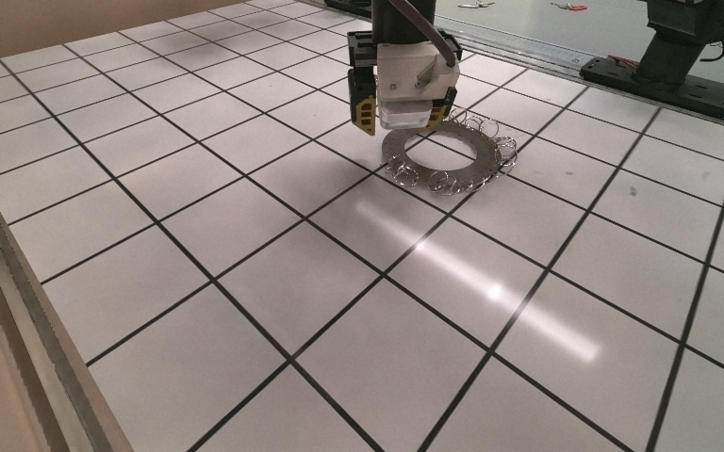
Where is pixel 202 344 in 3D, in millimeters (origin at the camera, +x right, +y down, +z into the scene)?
(-115, 85, 258)

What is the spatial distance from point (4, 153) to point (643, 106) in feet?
2.742

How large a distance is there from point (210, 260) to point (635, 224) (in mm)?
399

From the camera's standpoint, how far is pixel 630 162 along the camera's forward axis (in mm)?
419

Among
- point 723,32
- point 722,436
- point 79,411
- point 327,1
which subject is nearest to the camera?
point 722,436

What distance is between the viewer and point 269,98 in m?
0.527

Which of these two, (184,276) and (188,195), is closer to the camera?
(184,276)

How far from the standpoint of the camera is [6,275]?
0.324 metres

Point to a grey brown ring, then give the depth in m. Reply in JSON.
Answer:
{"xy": [484, 166], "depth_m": 0.403}

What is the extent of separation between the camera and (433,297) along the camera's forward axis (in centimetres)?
28.7

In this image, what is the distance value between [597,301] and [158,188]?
1.394 feet

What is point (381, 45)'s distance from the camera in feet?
1.038

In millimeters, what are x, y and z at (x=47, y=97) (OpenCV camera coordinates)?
(-459, -188, 525)

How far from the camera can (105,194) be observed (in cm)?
37.3

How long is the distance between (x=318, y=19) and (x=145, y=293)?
0.723m

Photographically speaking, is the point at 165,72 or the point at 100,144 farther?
the point at 165,72

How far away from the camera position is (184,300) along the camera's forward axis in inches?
11.16

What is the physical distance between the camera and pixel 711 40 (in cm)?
46.6
